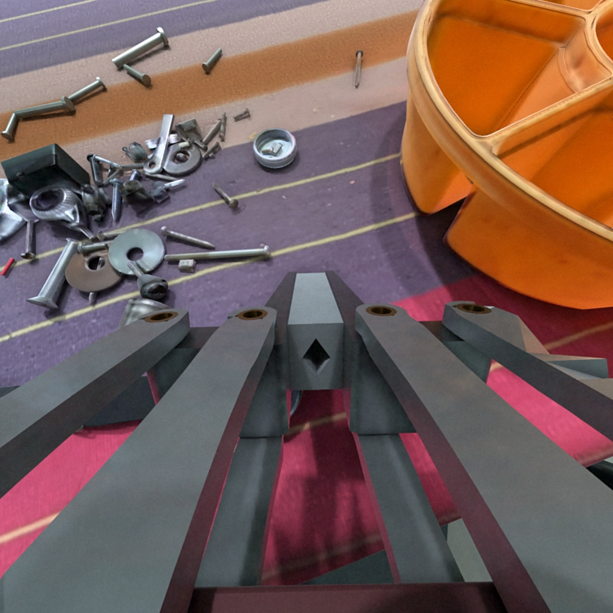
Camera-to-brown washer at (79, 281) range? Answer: Around 0.128 m
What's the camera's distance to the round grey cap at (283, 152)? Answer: Around 0.156 m
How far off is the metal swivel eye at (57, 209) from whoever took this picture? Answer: Around 0.134 m
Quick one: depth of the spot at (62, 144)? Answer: Around 0.168 m
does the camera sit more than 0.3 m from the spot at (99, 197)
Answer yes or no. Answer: No
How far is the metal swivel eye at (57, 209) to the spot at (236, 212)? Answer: Around 0.096 m
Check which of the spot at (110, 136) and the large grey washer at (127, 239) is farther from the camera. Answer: The spot at (110, 136)
